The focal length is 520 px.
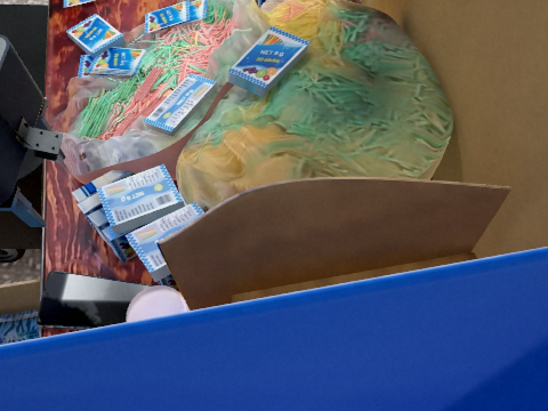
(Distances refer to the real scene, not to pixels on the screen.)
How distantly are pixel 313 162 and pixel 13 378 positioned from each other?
0.46m

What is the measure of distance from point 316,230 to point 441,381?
8.26 inches

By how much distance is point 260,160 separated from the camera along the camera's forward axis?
668 mm

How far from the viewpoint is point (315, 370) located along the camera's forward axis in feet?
1.19

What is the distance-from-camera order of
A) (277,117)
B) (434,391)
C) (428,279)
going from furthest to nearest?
1. (277,117)
2. (434,391)
3. (428,279)

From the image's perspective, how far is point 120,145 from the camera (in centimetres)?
74.0

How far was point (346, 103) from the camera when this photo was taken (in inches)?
28.05

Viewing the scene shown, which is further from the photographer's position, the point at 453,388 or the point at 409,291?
the point at 453,388

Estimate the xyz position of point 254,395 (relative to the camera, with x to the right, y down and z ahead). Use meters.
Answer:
(-0.015, 0.142, 0.390)

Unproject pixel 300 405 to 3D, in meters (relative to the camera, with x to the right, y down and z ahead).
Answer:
(0.023, 0.174, 0.453)

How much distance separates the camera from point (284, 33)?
2.499ft

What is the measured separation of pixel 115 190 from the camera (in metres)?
0.71

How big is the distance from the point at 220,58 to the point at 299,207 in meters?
0.35

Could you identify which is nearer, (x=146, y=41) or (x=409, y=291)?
(x=409, y=291)

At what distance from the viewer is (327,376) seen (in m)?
0.38

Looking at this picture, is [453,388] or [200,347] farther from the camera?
[453,388]

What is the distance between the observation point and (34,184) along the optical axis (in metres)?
1.11

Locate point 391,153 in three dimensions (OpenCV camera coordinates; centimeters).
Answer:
(15.1, -6.7, 67.2)

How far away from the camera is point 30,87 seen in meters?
0.57

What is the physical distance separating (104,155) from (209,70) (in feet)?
0.72

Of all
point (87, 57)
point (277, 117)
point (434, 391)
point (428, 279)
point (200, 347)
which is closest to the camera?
point (428, 279)

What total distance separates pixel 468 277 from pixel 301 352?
0.365 feet

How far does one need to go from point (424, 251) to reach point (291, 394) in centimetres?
30.6
